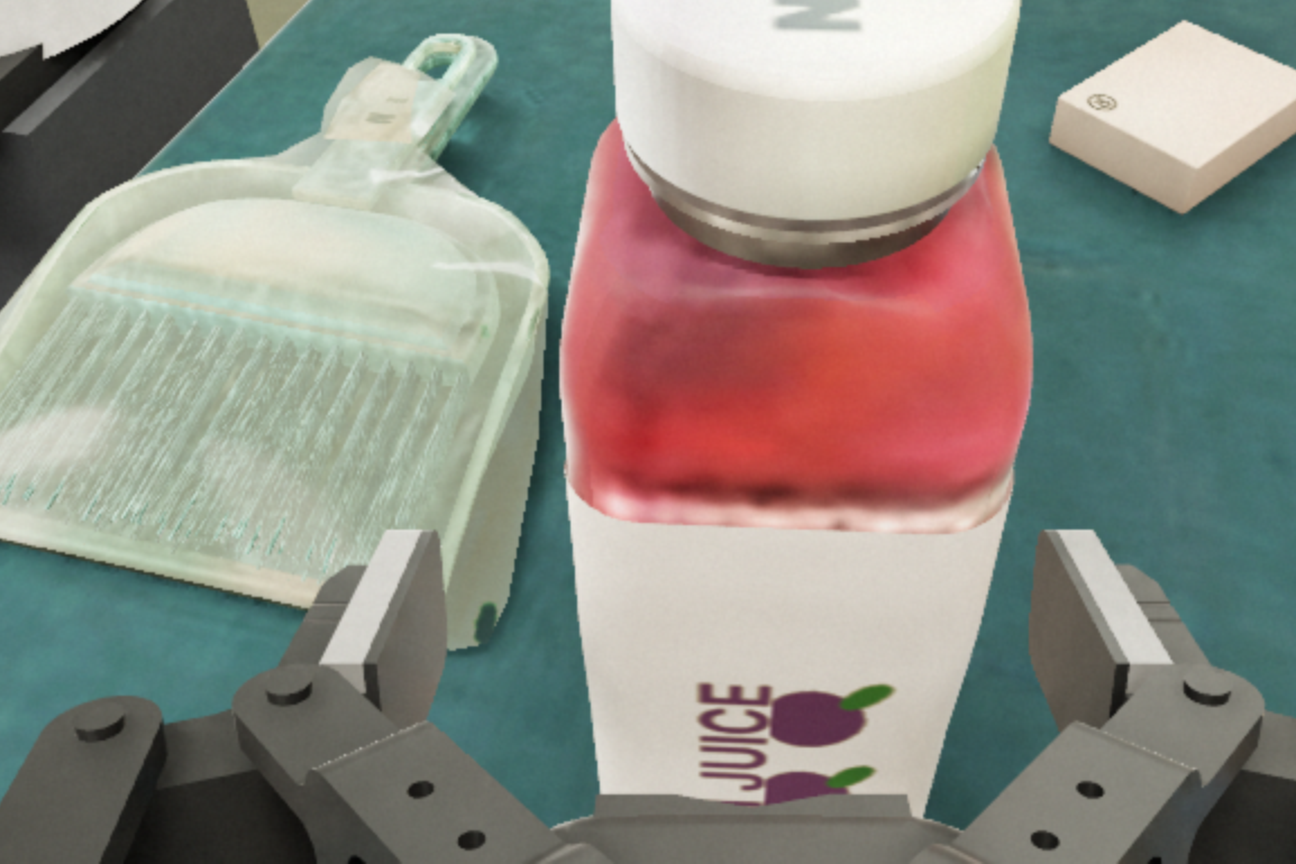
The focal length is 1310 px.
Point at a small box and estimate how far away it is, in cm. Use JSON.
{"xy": [1229, 106], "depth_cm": 42.3}
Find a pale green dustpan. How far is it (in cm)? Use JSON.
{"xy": [347, 290], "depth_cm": 34.3}
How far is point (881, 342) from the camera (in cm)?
14.1
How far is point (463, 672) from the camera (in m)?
0.30
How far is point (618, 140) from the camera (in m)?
0.16
